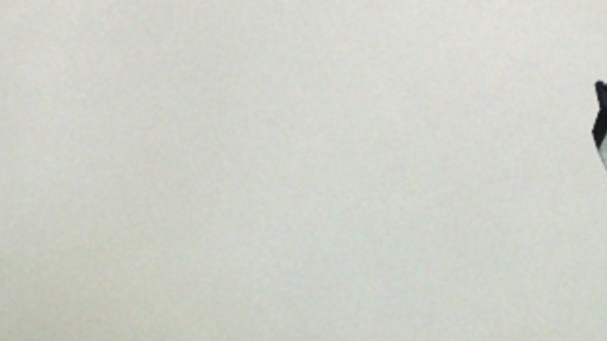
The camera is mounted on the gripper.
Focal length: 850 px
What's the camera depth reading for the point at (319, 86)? Around 0.357 m.
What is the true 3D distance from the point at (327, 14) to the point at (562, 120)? Around 0.106 m.
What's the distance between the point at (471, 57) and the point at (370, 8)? Around 0.048 m.
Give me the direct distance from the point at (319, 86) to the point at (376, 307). Around 0.095 m.
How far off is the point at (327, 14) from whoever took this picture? Around 0.363 m.
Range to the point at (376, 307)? Around 0.329 m.
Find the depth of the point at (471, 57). Around 0.338 m.
